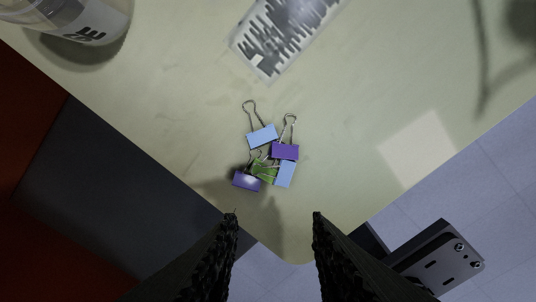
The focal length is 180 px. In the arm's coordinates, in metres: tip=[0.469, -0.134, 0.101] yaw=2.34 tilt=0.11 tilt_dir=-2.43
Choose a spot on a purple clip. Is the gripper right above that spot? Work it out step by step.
Purple clip: at (275, 152)
Spot straight below the gripper: (272, 153)
Gap right in the image: about 0.003 m
Gap up in the image: about 0.008 m
Image right, in the arm's axes = (cos(yaw), sin(yaw)) = (cos(2.34), sin(2.34)) = (-0.696, 0.718)
Image up, in the arm's axes = (-sin(yaw), cos(yaw)) = (-0.718, -0.696)
Move = gap right * image right + gap up * image up = 0.003 * (-0.696, 0.718) + 0.008 * (-0.718, -0.696) = (-0.008, -0.003) m
Goal = tip + move = (0.469, -0.134) + (-0.008, -0.003) = (0.461, -0.137) m
Distance to move = sqrt((-0.008)^2 + (-0.003)^2) = 0.009 m
Lined up (within 0.02 m)? 0.009 < 0.02, so yes
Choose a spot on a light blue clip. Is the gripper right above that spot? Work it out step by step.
Light blue clip: at (286, 176)
Spot straight below the gripper: (272, 153)
Gap right in the image: about 0.016 m
Gap up in the image: about -0.022 m
Image right, in the arm's axes = (cos(yaw), sin(yaw)) = (cos(2.34), sin(2.34)) = (-0.696, 0.718)
Image up, in the arm's axes = (-sin(yaw), cos(yaw)) = (-0.718, -0.696)
Move = gap right * image right + gap up * image up = 0.016 * (-0.696, 0.718) + (-0.022) * (-0.718, -0.696) = (0.005, 0.027) m
Goal = tip + move = (0.469, -0.134) + (0.005, 0.027) = (0.474, -0.107) m
Distance to move = sqrt(0.005^2 + 0.027^2) = 0.027 m
Lined up (within 0.02 m)? 0.027 >= 0.02, so no
